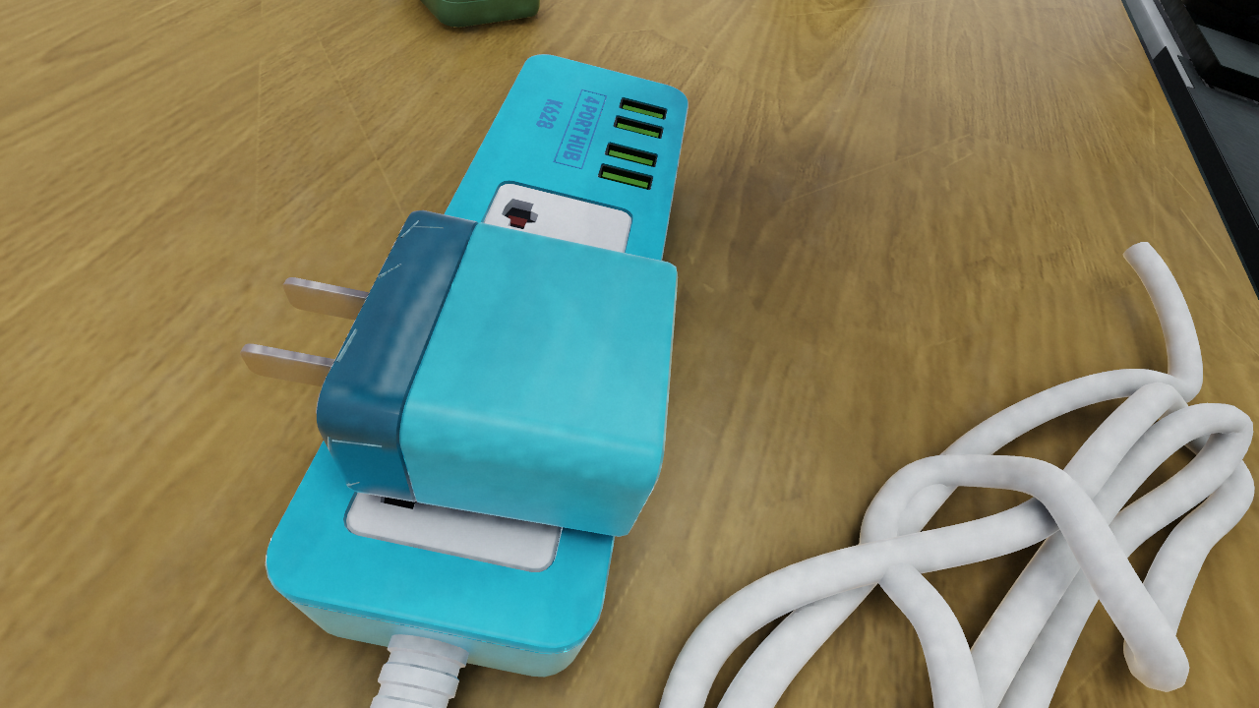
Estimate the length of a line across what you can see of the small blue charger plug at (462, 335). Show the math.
True size ~ 4.1 cm
Endpoints: (434, 505), (482, 223)
Apparent size = sqrt((482 - 434)**2 + (505 - 223)**2) = 286 px
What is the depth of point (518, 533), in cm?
9.1
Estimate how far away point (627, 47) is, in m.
0.24
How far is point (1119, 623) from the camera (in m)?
0.11
